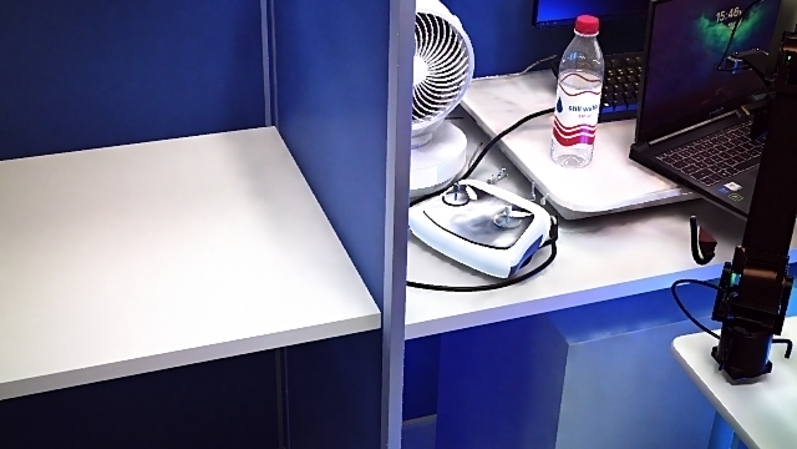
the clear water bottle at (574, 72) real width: 0.2 feet.
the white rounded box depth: 4.8 feet.
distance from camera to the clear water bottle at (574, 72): 5.1 feet.
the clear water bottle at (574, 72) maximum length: 0.7 feet.
